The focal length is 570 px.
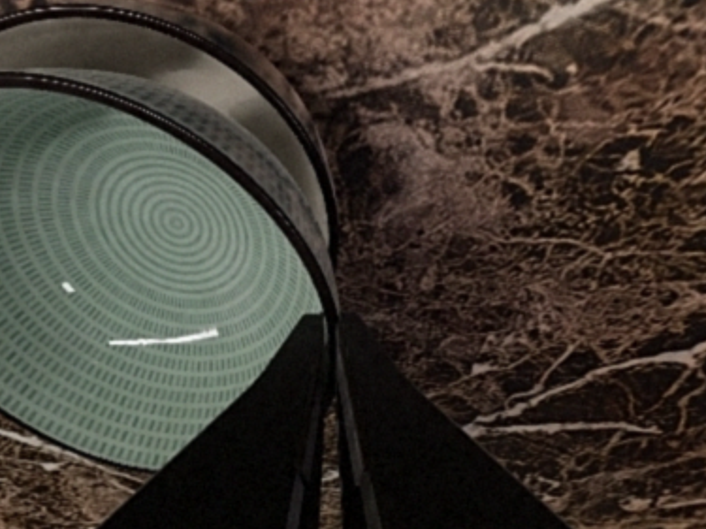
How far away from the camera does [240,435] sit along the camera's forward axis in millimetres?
74

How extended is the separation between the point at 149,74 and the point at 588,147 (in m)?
0.150

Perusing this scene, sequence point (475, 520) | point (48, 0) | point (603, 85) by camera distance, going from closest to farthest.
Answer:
point (475, 520) < point (48, 0) < point (603, 85)

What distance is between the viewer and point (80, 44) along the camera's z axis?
0.534 ft

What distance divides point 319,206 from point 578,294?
4.95 inches

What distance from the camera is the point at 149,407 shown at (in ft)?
0.554

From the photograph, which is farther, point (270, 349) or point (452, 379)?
point (452, 379)

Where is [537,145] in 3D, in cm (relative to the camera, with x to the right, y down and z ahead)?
(6.4, -4.2, 20.5)

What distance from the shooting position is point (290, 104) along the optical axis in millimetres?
137

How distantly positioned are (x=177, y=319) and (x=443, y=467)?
126 millimetres

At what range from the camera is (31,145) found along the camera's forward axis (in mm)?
140

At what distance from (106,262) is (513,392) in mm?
187

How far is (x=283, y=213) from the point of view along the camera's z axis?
103 mm

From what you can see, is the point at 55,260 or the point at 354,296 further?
the point at 354,296

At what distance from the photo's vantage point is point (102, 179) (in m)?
0.154

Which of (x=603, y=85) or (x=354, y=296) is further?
(x=354, y=296)

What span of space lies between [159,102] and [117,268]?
0.085 meters

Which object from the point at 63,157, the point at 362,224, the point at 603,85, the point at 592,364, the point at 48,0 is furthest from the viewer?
the point at 592,364

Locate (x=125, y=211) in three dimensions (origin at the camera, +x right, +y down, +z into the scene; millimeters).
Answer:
(-66, -15, 162)

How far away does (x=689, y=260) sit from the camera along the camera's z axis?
23.2 centimetres

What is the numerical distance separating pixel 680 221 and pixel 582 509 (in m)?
0.174

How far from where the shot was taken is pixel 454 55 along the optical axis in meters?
0.188

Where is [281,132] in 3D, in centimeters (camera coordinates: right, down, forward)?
(-2.3, -4.2, 18.2)
